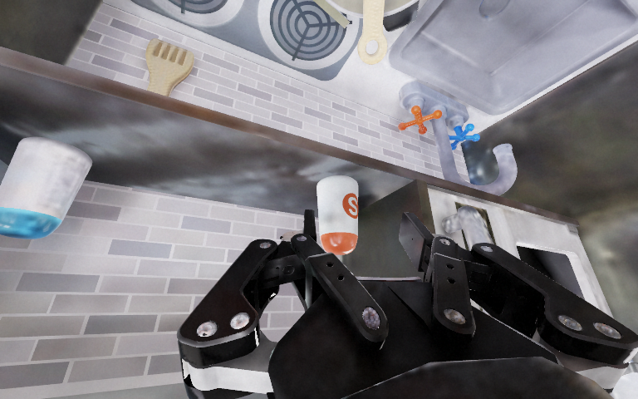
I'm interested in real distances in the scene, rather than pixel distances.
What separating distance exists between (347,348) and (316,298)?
0.035 metres

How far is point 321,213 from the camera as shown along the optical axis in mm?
192

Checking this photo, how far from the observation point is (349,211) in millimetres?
186

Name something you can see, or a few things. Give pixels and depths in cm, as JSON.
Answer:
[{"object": "white shaker", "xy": [345, 208], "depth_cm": 18.5}, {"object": "wooden spoon", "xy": [374, 15], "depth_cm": 21.7}, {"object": "faucet", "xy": [449, 163], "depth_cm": 34.5}, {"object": "cross-shaped tap handle", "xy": [421, 119], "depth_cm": 35.3}, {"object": "blue tap handle", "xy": [460, 133], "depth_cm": 39.2}, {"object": "wooden spatula", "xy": [179, 61], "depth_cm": 27.7}]

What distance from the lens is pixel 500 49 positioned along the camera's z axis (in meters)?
0.392

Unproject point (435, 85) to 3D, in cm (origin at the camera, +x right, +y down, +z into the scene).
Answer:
(17.3, -16.9, 36.7)

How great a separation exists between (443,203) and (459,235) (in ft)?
0.100

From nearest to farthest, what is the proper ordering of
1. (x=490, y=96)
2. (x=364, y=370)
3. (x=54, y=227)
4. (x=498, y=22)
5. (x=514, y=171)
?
(x=364, y=370), (x=54, y=227), (x=514, y=171), (x=498, y=22), (x=490, y=96)

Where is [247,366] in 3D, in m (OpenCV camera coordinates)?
(-0.020, 0.048, 0.071)

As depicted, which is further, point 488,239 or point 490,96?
point 490,96

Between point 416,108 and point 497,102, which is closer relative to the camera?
point 416,108

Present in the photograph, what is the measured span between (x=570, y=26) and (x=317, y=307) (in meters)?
0.514

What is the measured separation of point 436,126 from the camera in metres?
0.373

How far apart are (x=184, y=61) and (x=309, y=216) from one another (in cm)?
25.4

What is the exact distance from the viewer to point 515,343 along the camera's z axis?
0.074 meters

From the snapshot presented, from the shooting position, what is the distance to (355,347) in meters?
0.069

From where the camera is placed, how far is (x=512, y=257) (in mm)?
113

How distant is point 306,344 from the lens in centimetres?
7.1
